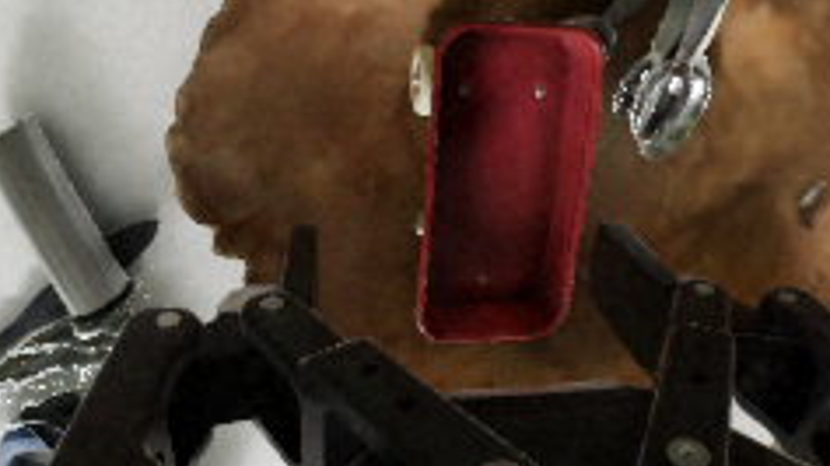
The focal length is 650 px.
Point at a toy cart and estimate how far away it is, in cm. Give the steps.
Pixel: (509, 225)
Opposite edges: (427, 180), (591, 180)
Size in the image = 591 - 427 = 164 px
Real size ~ 5.0 cm
Distance from the camera = focal length * real size / size in the image = 650 * 5.0 / 164 = 19.8 cm
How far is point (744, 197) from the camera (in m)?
0.237
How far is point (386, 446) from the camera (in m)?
0.077
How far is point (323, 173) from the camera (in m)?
0.213
